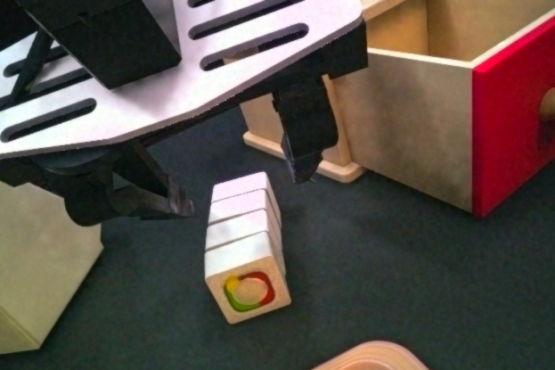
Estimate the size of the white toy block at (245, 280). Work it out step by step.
Physical span ≈ 4.2 cm
Endpoints: (232, 243), (258, 315)
Span in pixels = √((258 − 232)² + (315 − 243)²) = 77 px
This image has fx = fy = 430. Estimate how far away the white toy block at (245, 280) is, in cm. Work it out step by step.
Depth = focal length × physical span / span in pixels = 430 × 4.2 / 77 = 23.5 cm
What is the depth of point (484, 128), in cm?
20.6
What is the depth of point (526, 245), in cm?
22.1
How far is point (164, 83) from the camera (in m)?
0.14
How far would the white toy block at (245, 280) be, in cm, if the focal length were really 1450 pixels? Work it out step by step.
Depth = focal length × physical span / span in pixels = 1450 × 4.2 / 77 = 79.1 cm
